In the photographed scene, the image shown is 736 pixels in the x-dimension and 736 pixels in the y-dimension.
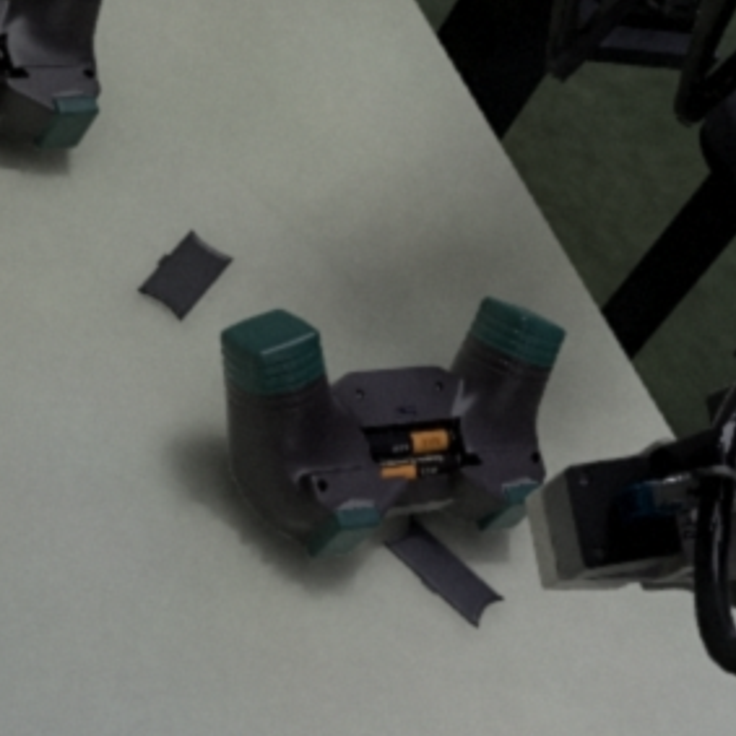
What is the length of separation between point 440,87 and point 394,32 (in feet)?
0.131

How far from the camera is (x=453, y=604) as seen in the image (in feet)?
2.589

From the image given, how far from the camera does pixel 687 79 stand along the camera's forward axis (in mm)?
788

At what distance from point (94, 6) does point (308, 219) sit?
5.25 inches

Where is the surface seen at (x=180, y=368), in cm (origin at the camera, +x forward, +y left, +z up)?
(80.9, 7.6, 0.0)

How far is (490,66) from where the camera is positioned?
47.86 inches

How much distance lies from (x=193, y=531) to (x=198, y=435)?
0.158ft

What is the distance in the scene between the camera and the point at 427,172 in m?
0.967

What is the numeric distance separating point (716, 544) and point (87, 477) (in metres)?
0.301

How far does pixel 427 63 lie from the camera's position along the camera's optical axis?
1.027m

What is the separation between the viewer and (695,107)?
80.0cm

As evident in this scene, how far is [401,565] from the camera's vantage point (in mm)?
793

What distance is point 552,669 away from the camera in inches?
31.25

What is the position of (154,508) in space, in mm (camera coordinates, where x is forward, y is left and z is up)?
(756, 80, -53)

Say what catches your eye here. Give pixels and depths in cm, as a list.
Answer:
- dark grey battery cover [427, 568]: 79.5 cm
